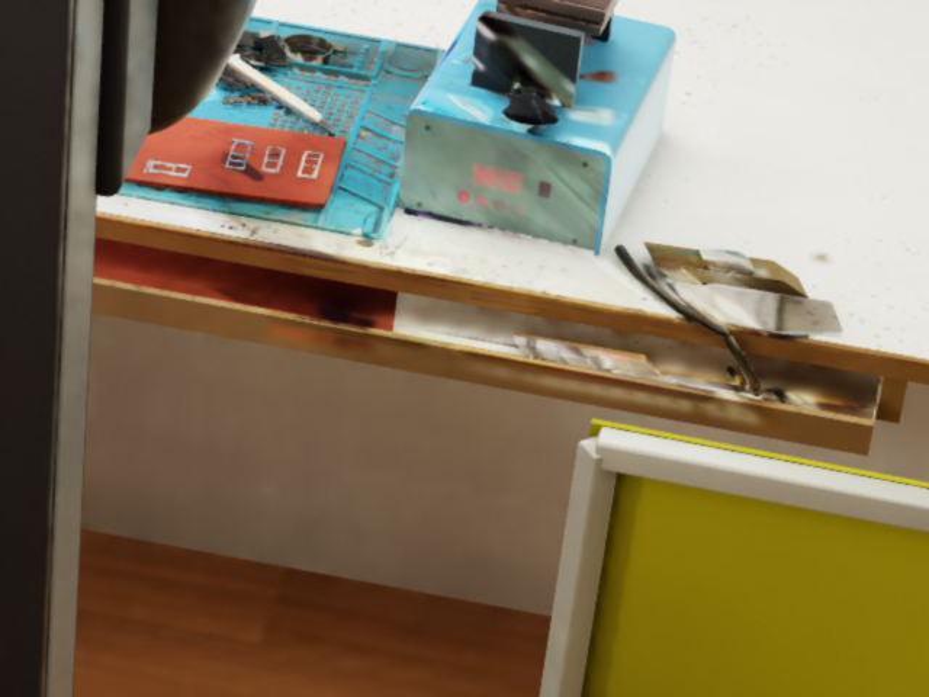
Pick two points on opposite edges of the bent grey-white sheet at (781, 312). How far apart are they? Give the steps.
Actual span ≈ 11.3 cm
Edge pixels: (688, 298), (838, 321)
Apparent span = √((838 − 688)² + (321 − 298)²) = 152 px
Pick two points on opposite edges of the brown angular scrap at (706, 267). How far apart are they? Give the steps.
Actual span ≈ 11.3 cm
Edge pixels: (653, 260), (801, 282)
Apparent span = √((801 − 653)² + (282 − 260)²) = 150 px
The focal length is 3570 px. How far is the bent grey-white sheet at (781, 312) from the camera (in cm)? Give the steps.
Distance from the camera = focal length × actual span / apparent span = 3570 × 11.3 / 152 = 265.4 cm
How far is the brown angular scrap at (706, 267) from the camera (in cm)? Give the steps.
Distance from the camera = focal length × actual span / apparent span = 3570 × 11.3 / 150 = 268.9 cm
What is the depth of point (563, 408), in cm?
344.1
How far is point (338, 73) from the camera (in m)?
2.868
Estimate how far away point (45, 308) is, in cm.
214.2
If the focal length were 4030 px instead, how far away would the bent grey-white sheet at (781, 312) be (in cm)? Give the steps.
Distance from the camera = focal length × actual span / apparent span = 4030 × 11.3 / 152 = 299.6 cm
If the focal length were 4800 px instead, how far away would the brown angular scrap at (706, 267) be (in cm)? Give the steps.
Distance from the camera = focal length × actual span / apparent span = 4800 × 11.3 / 150 = 361.6 cm
